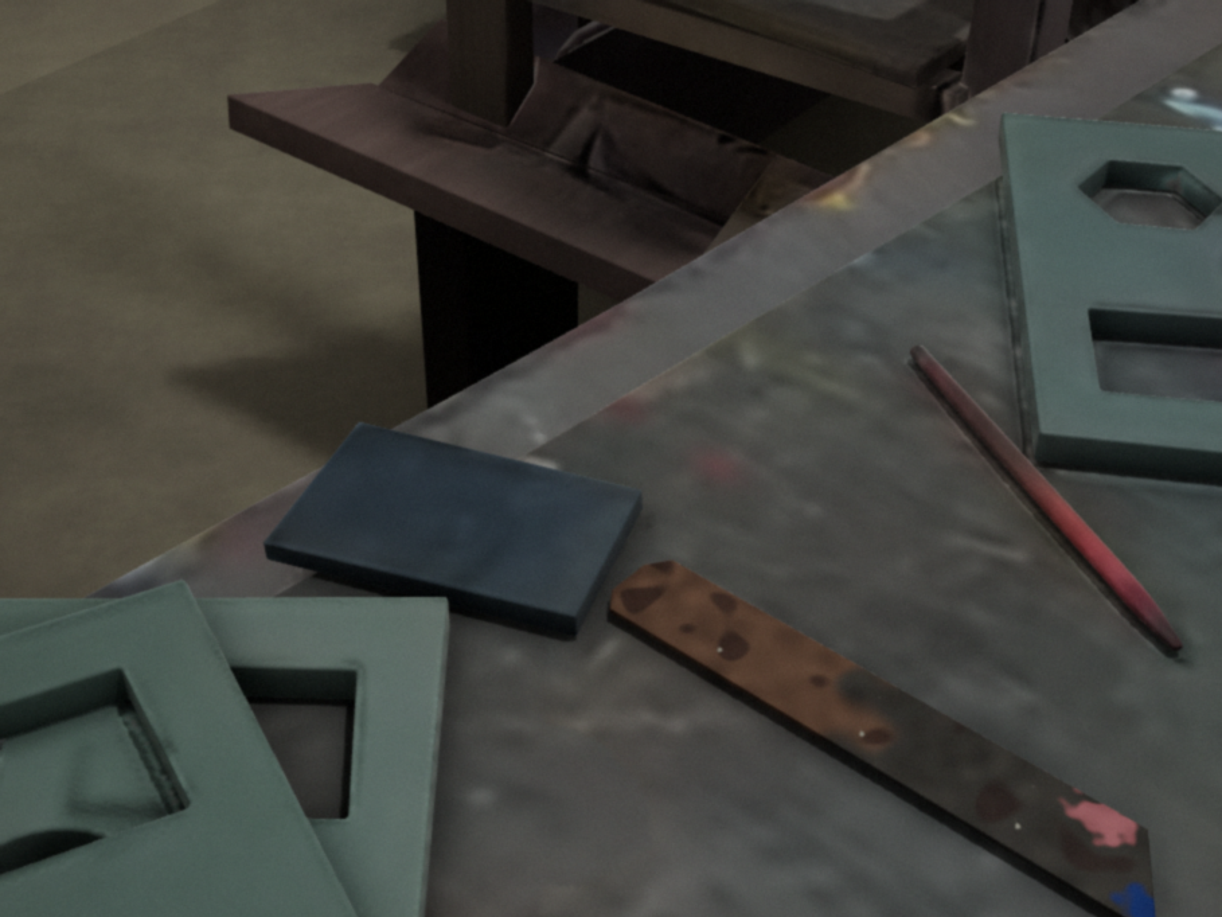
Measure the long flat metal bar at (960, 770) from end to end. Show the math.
Real span ~ 10.5 cm
Edges: (633, 574), (1153, 886)
Span in the image = sqrt((1153 - 633)**2 + (886 - 574)**2) = 606 px
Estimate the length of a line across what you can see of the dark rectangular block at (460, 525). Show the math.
Real span ~ 6.1 cm
Edges: (306, 487), (613, 564)
Span in the image = sqrt((613 - 306)**2 + (564 - 487)**2) = 317 px
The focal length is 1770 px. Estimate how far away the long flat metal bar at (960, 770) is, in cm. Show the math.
Depth = focal length * real span / span in the image = 1770 * 10.5 / 606 = 30.7 cm
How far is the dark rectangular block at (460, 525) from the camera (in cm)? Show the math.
Depth = focal length * real span / span in the image = 1770 * 6.1 / 317 = 34.1 cm
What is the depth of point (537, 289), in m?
1.31
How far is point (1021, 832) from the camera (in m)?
0.28
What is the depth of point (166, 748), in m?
0.27
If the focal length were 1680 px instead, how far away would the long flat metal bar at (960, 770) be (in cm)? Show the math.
Depth = focal length * real span / span in the image = 1680 * 10.5 / 606 = 29.1 cm
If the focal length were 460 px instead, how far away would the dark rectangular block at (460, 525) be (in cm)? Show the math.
Depth = focal length * real span / span in the image = 460 * 6.1 / 317 = 8.9 cm
